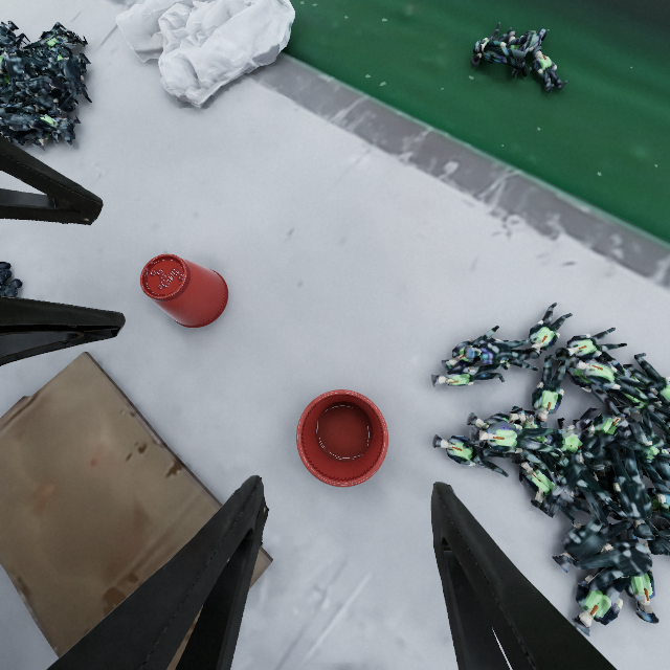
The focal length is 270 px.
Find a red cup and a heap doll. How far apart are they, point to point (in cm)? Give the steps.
Red cup: at (328, 445), depth: about 13.2 cm
Heap doll: at (486, 350), depth: about 12.9 cm
Gap in the image plane: about 8.8 cm
Depth gap = 13.2 - 12.9 = 0.3 cm
Total distance = sqrt(gap in the image plane^2 + depth gap^2) = sqrt(8.8^2 + 0.3^2) = 8.8 cm
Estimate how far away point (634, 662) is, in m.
0.116
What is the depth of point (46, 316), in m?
0.089
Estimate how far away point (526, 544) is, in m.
0.128
